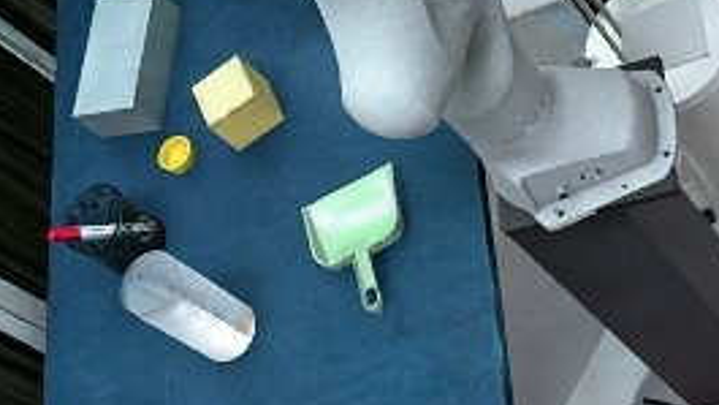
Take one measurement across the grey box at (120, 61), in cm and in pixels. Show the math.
True size ≈ 11.5 cm
Opposite edges: (84, 55), (170, 70)
Size in pixels = √((170 − 84)² + (70 − 55)²) = 87 px
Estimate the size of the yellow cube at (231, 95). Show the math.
True size ≈ 9.7 cm
Opposite edges: (214, 70), (259, 135)
Size in pixels = √((259 − 214)² + (135 − 70)²) = 79 px
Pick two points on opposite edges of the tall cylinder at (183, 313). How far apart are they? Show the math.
True size ≈ 7.5 cm
Opposite edges: (171, 335), (206, 277)
Size in pixels = √((206 − 171)² + (335 − 277)²) = 68 px
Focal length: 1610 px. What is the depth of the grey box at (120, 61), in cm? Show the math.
Distance from the camera = focal length × true size ÷ size in pixels = 1610 × 11.5 ÷ 87 = 212.8 cm
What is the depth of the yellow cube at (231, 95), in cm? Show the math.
Distance from the camera = focal length × true size ÷ size in pixels = 1610 × 9.7 ÷ 79 = 197.7 cm
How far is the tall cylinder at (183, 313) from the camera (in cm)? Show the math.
Distance from the camera = focal length × true size ÷ size in pixels = 1610 × 7.5 ÷ 68 = 177.6 cm
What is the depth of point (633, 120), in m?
1.711
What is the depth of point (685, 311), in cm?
204.7
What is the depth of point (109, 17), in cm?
213.0
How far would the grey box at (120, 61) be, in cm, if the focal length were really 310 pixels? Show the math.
Distance from the camera = focal length × true size ÷ size in pixels = 310 × 11.5 ÷ 87 = 41.0 cm
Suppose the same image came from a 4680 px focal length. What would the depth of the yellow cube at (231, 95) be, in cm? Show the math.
Distance from the camera = focal length × true size ÷ size in pixels = 4680 × 9.7 ÷ 79 = 574.6 cm
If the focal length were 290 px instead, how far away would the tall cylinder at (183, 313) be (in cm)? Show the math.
Distance from the camera = focal length × true size ÷ size in pixels = 290 × 7.5 ÷ 68 = 32.0 cm
